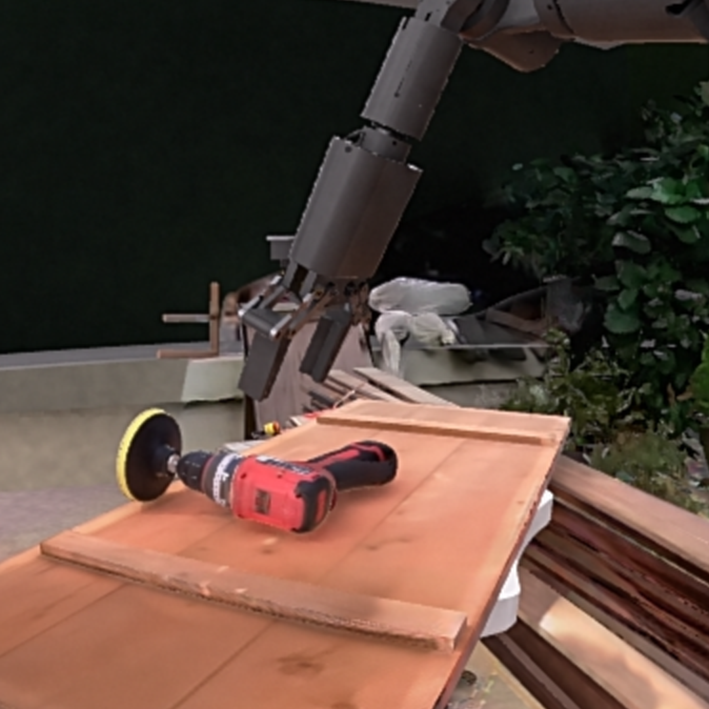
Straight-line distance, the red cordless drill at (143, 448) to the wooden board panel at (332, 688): 0.350 meters.
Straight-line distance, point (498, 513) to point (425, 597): 0.196 meters.
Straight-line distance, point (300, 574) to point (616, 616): 0.511 meters.
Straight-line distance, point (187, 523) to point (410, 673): 0.303 meters.
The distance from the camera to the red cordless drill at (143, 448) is 0.631 meters.
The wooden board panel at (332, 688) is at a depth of 0.352 meters.
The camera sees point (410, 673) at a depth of 0.369 meters.
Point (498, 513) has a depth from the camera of 0.643 meters.
